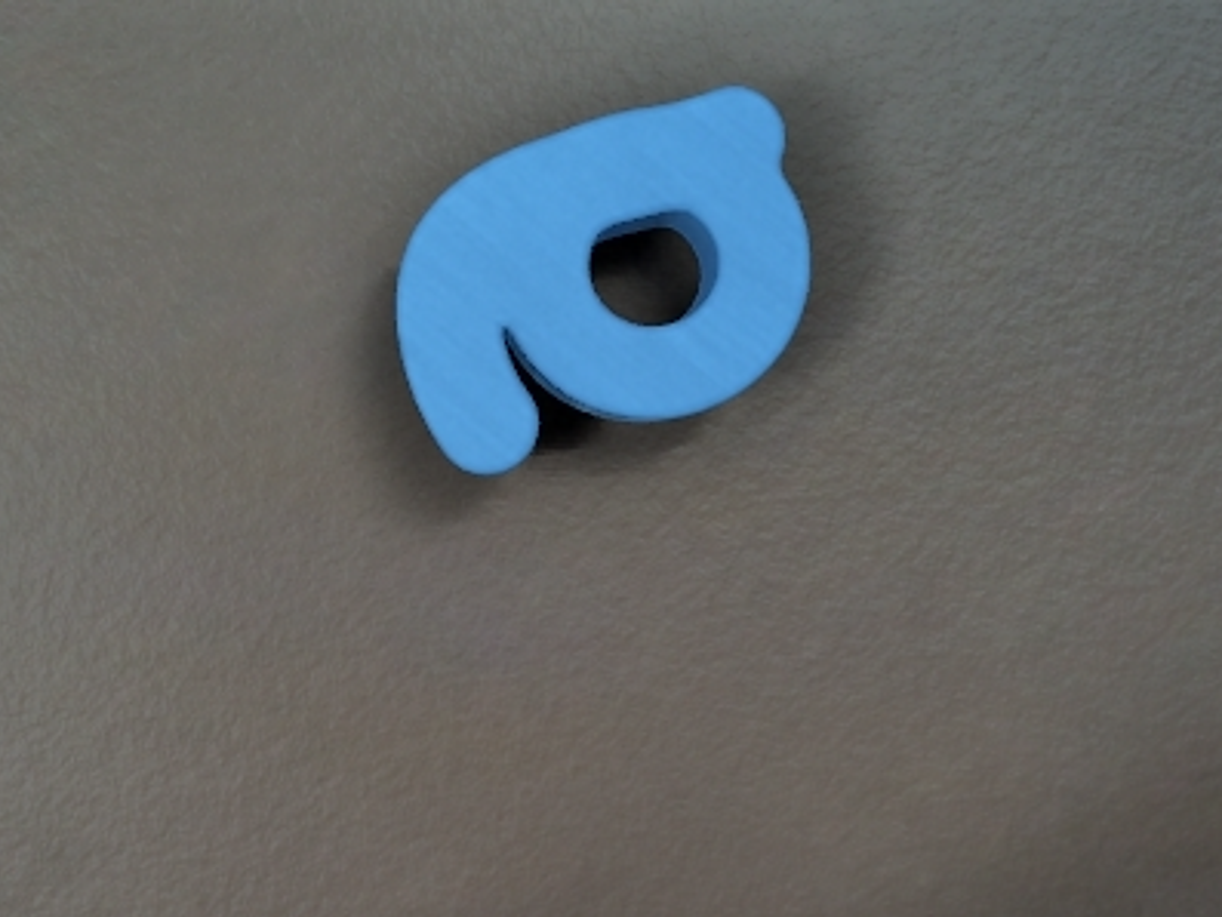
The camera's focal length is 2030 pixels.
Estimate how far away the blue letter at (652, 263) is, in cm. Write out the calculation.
Actual size ~ 3.1 cm
Edge pixels: (400, 341), (803, 218)
Size in the image = sqrt((803 - 400)**2 + (341 - 218)**2) = 421 px
Depth = focal length * actual size / size in the image = 2030 * 3.1 / 421 = 14.9 cm
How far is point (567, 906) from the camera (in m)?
0.162
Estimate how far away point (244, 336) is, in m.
0.161
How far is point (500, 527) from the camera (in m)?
0.161
